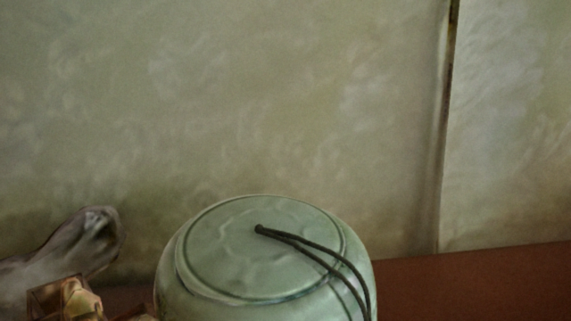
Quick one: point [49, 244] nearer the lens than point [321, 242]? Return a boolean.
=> False
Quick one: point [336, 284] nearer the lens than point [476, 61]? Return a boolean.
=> True
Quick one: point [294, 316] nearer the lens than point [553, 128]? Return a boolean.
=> True
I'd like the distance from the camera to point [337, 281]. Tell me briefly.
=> Looking through the camera, point [337, 281] is about 34.3 centimeters away.
